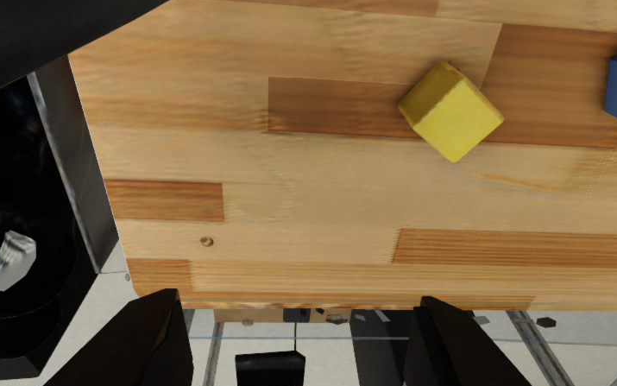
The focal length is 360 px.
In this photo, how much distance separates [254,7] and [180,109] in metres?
0.061

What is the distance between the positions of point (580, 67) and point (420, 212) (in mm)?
108

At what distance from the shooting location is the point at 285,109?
0.184 m

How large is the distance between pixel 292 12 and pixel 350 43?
29 mm

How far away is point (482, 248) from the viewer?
0.244 metres

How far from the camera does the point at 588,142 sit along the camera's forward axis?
0.664 feet

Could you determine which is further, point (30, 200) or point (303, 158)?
point (30, 200)

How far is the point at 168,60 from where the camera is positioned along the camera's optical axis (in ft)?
0.552

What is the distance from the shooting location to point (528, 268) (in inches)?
10.14

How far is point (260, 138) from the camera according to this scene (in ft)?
0.630

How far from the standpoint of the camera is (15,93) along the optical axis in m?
0.322

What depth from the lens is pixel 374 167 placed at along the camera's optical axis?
0.672 feet

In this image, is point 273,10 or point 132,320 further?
point 273,10

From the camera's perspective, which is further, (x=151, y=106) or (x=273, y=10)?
(x=151, y=106)

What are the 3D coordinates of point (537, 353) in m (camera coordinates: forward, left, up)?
(0.531, -0.334, -0.234)

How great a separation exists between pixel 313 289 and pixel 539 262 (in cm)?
15.9

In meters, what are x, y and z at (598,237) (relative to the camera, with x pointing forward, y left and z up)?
(0.243, -0.194, -0.029)

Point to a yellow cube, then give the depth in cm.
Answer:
[466,119], 15.9 cm
